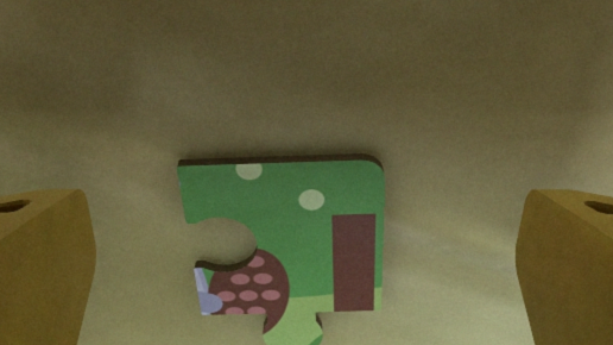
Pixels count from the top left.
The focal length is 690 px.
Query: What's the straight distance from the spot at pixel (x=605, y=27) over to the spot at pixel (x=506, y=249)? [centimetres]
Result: 5.2 cm
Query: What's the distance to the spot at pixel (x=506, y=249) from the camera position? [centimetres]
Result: 15.1 cm
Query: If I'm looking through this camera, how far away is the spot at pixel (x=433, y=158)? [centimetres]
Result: 13.8 cm
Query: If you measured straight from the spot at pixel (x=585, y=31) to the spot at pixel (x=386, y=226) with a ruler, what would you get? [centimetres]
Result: 5.5 cm
